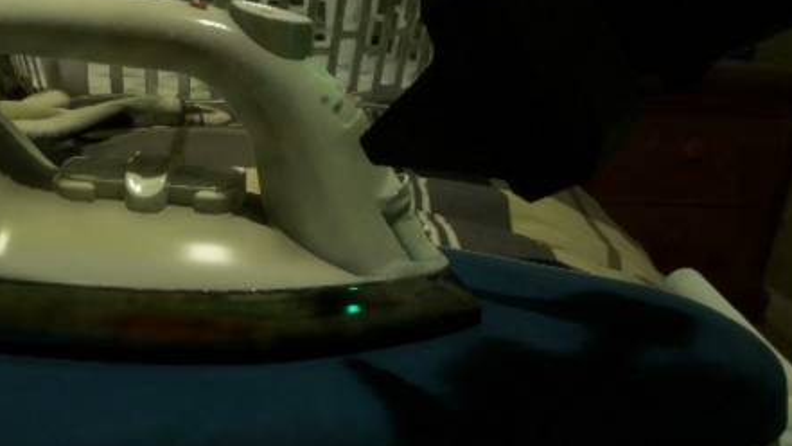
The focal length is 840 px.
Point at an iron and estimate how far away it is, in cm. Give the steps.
Location: (198, 276)
Edges: (146, 365), (176, 0)
Span in the image = √((176 − 146)² + (365 − 0)²) = 366 px
Real span ≈ 13.6 cm
Distance from the camera = focal length × real span ÷ span in the image = 840 × 13.6 ÷ 366 = 31.2 cm
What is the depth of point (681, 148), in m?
1.906
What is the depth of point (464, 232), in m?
0.515
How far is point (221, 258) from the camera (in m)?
0.322
